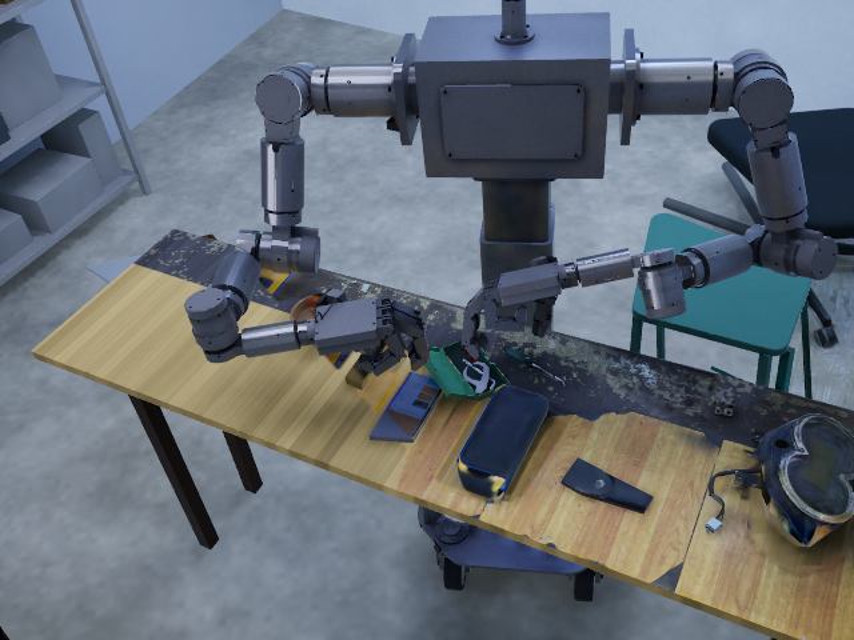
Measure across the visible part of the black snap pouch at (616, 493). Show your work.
True size ≈ 14.0 cm
Opposite edges: (568, 470), (647, 509)
Size in pixels = √((647 − 568)² + (509 − 470)²) = 88 px
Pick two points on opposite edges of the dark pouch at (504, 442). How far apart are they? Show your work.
True size ≈ 10.0 cm
Opposite edges: (473, 427), (525, 453)
Size in pixels = √((525 − 473)² + (453 − 427)²) = 58 px
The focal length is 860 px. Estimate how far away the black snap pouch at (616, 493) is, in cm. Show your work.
Distance = focal length × true size ÷ size in pixels = 860 × 14.0 ÷ 88 = 136.8 cm
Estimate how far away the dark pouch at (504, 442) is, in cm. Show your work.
Distance = focal length × true size ÷ size in pixels = 860 × 10.0 ÷ 58 = 148.3 cm
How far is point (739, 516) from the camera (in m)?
1.34
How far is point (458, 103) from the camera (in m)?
1.42
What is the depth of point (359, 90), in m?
1.49
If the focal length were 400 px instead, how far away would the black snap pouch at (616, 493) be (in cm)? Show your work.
Distance = focal length × true size ÷ size in pixels = 400 × 14.0 ÷ 88 = 63.6 cm
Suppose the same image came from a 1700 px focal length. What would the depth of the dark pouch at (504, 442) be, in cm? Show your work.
Distance = focal length × true size ÷ size in pixels = 1700 × 10.0 ÷ 58 = 293.1 cm
